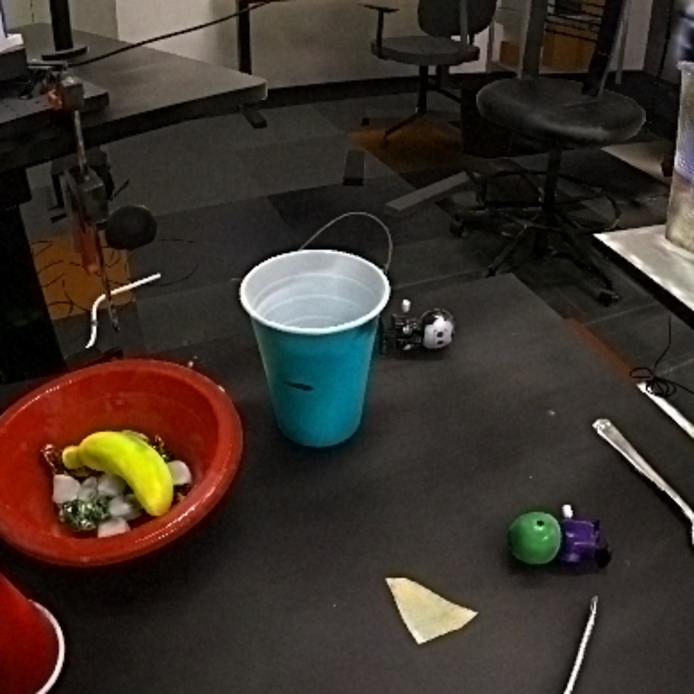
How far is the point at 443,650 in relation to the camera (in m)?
0.325

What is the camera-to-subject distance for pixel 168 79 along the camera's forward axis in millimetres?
603

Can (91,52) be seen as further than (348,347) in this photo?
Yes

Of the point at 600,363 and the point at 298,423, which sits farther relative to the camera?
the point at 600,363

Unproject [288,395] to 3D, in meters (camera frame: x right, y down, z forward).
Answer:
(-0.039, 0.032, 0.417)

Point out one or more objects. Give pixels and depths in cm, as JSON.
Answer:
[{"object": "red bowl", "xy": [213, 421], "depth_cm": 40.8}]

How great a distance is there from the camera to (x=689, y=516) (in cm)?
37.8

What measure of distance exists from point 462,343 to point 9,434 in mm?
373

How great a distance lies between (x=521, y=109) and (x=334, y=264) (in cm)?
150.2

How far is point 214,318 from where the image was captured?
6.103ft

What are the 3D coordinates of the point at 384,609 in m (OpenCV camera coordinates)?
(0.021, 0.153, 0.348)

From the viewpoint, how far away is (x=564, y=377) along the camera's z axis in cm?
51.0

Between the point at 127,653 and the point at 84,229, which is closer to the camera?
the point at 127,653

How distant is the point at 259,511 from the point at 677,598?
0.274 metres

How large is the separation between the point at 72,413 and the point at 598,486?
1.248ft

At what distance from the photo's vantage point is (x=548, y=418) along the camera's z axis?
47.2 centimetres

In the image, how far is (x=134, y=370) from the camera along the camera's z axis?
44.2 cm

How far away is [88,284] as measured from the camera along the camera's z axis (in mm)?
2019
